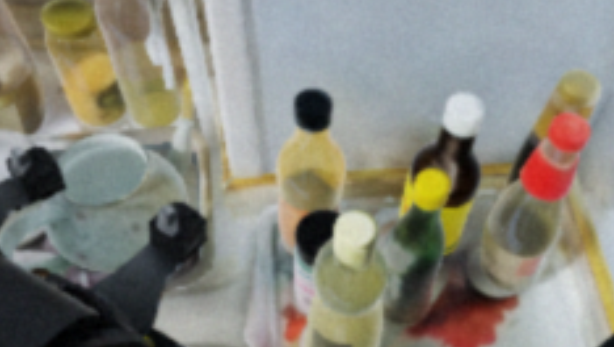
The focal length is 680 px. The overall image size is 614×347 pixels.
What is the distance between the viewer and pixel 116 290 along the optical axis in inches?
16.97

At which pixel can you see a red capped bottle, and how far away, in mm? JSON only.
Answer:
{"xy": [515, 256], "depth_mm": 668}

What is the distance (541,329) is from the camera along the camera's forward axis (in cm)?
72.3

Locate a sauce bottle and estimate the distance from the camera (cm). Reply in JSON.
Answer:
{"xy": [310, 172], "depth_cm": 63.2}

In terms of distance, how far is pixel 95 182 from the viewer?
31.62 inches

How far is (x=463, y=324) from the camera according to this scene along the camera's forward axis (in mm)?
728

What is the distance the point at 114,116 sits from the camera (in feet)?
2.853

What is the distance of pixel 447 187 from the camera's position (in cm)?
54.9

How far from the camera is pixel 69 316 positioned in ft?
1.077
